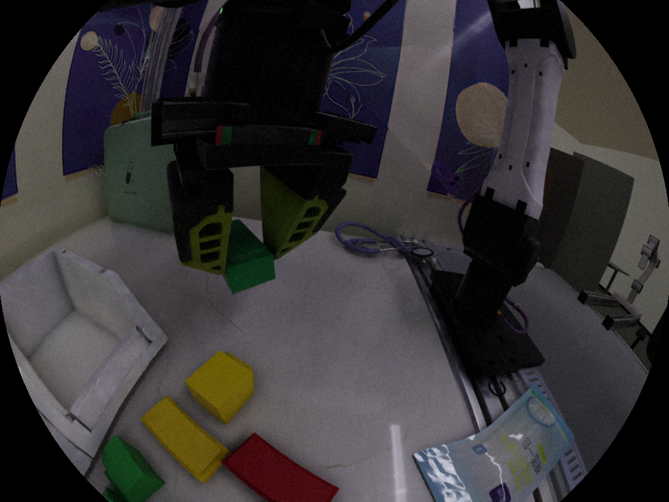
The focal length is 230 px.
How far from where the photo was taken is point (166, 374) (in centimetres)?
14.1

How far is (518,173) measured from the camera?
16.2 cm

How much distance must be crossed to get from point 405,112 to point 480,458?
22.62 inches

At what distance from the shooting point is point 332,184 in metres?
0.110

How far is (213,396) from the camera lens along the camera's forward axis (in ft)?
0.378

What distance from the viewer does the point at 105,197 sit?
0.375 metres

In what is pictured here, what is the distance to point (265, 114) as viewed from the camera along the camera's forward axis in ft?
0.238

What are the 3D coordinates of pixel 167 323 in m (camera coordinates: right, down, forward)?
(-0.174, 0.075, 0.191)

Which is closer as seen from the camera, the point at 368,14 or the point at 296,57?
the point at 296,57

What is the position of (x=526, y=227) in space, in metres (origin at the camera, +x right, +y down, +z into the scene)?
(0.180, -0.022, 0.164)

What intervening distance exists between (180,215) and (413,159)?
510mm

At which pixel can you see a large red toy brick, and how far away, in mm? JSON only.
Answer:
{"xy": [247, 457], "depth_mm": 90}

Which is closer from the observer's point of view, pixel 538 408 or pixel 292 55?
pixel 292 55

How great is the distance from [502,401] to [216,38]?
0.350 metres

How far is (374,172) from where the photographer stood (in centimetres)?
50.0

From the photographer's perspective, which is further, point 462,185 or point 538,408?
point 462,185

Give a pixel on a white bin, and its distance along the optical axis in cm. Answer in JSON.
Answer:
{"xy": [95, 312], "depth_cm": 13.7}

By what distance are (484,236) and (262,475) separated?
26.5 centimetres

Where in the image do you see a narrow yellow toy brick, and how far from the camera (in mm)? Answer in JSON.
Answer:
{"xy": [195, 451], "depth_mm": 87}

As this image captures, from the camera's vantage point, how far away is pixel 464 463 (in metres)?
0.102
